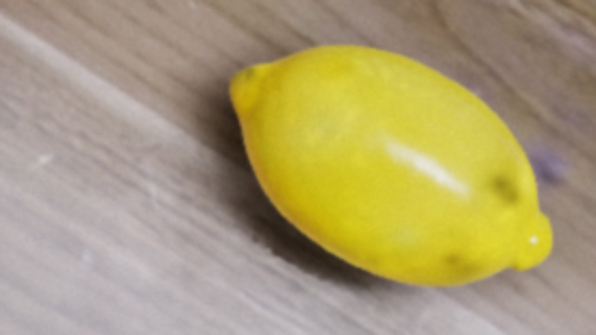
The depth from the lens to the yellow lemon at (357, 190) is 98.0 cm.
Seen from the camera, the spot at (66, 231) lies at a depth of 102.0 cm.
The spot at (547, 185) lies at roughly 104.3 cm from the camera.
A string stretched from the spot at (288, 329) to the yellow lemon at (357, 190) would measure 6.2 cm.
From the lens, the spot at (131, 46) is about 103.2 cm away.
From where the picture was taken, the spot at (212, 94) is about 103.3 cm away.
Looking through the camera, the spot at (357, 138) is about 97.9 cm away.
